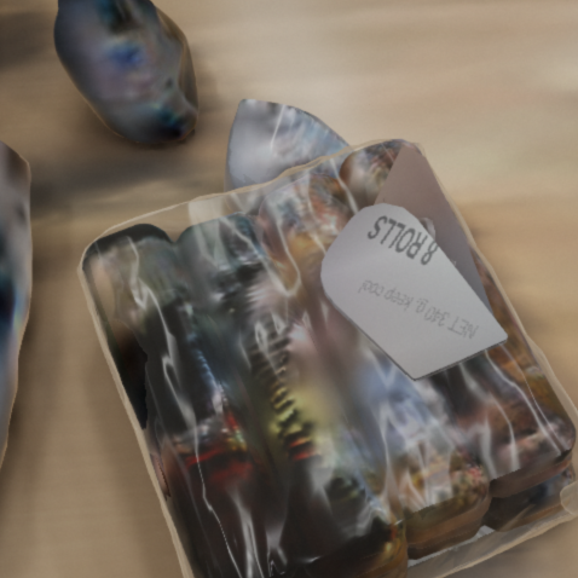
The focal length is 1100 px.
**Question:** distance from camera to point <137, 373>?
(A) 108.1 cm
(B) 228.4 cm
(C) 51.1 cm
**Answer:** (C) 51.1 cm

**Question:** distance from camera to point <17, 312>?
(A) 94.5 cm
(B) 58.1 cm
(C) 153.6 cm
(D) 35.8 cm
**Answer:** (B) 58.1 cm

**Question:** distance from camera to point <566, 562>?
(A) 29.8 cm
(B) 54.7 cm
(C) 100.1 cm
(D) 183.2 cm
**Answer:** (B) 54.7 cm

